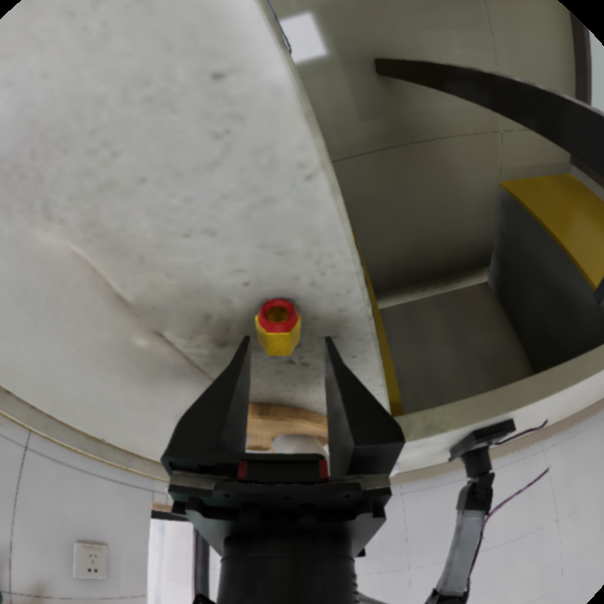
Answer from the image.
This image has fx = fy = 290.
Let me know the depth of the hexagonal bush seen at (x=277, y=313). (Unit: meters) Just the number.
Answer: 0.159
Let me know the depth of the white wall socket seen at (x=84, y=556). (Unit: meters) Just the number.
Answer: 0.278
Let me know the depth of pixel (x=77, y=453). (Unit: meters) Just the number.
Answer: 0.397
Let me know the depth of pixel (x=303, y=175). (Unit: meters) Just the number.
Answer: 0.105
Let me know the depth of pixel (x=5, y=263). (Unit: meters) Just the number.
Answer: 0.113
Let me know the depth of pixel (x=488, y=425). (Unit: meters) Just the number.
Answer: 0.460
